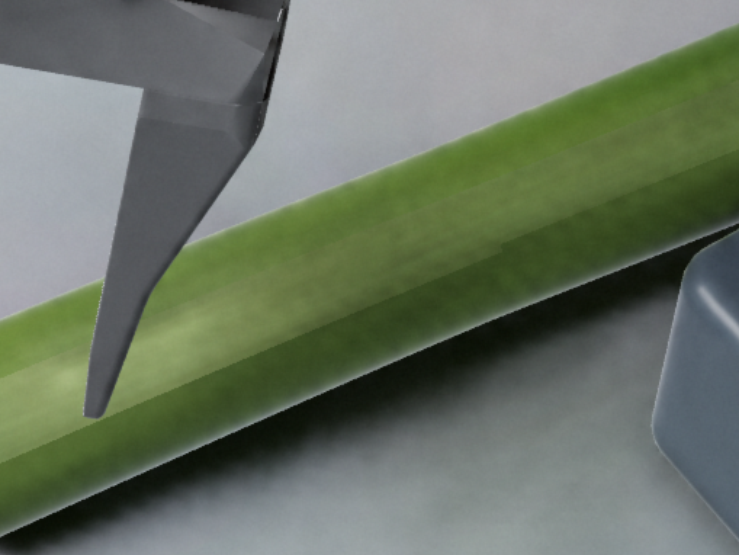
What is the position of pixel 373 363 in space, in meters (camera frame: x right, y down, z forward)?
(0.001, 0.018, 0.794)

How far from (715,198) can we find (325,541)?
0.363 ft

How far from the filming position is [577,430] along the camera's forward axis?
0.816 m

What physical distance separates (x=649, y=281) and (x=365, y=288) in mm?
89

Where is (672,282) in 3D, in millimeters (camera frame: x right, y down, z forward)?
(66, 1, 848)

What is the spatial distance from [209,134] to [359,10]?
259 mm

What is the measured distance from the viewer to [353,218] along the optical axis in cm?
78.8

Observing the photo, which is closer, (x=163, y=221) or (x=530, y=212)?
(x=163, y=221)

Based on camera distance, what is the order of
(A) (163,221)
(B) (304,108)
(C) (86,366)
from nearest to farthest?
(A) (163,221) → (C) (86,366) → (B) (304,108)

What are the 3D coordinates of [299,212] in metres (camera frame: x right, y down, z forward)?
(-0.014, -0.013, 0.791)

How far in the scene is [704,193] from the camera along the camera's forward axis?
2.677ft

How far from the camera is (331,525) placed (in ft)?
2.596

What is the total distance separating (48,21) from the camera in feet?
2.089

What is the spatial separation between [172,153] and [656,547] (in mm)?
192

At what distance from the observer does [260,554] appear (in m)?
0.784

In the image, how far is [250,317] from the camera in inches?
30.44

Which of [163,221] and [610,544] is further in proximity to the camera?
[610,544]

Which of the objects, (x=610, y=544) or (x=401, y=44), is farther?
(x=401, y=44)

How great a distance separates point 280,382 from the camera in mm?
780

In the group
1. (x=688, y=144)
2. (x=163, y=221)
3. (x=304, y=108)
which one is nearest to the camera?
(x=163, y=221)

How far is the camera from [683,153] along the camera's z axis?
812mm

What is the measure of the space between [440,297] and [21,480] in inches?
3.80

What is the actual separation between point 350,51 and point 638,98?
9.4 centimetres
